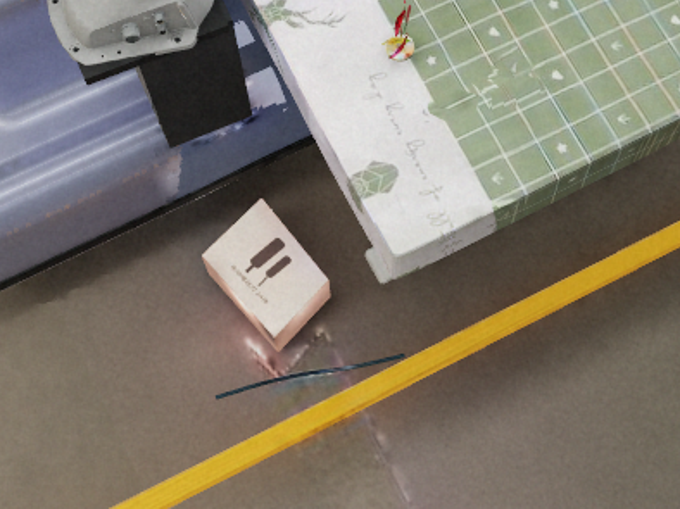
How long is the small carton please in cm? Approx. 22 cm.
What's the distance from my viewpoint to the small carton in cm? Approx. 232 cm.
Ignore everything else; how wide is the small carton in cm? Approx. 15 cm.
